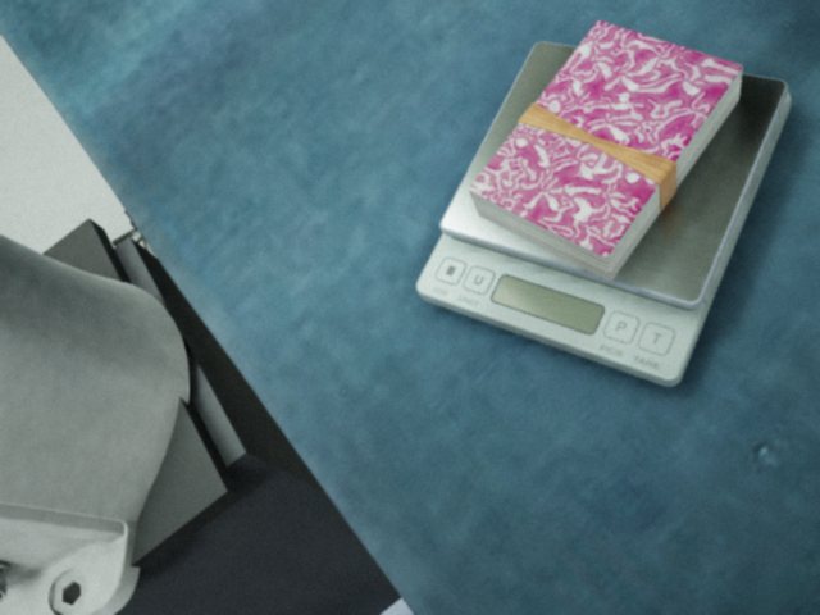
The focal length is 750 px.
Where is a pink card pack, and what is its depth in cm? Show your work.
Location: (561, 153)
Edges: (533, 243), (678, 44)
Size in the image = sqrt((678 - 533)**2 + (243 - 44)**2) = 246 px
Actual size ~ 9.0 cm
Distance = focal length * actual size / size in the image = 750 * 9.0 / 246 = 27.4 cm
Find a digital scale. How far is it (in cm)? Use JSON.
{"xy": [710, 208], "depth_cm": 26.2}
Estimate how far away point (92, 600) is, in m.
0.279
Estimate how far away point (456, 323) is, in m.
0.296
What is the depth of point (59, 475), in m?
0.260
